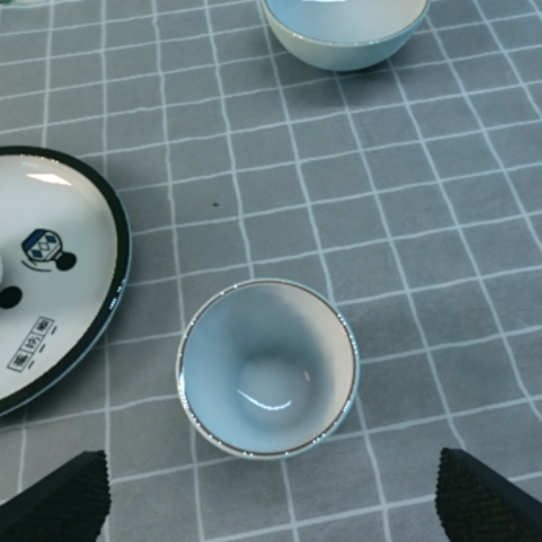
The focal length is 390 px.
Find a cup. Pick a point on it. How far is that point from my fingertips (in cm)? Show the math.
Where the fingertips would meet: at (273, 478), depth ~ 11.7 cm
Cup: at (261, 343), depth ~ 21.9 cm
Ahead = object depth - fingertip depth = 21.9 - 11.7 = 10.2 cm
Right of the fingertips ~ -0.9 cm
Down from the fingertips ~ -2.9 cm
Total distance = sqrt(ahead**2 + right**2 + down**2) = sqrt(10.2**2 + (-0.9)**2 + (-2.9)**2) = 10.6 cm
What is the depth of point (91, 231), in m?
0.262
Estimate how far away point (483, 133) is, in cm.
29.3
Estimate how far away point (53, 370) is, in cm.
21.1
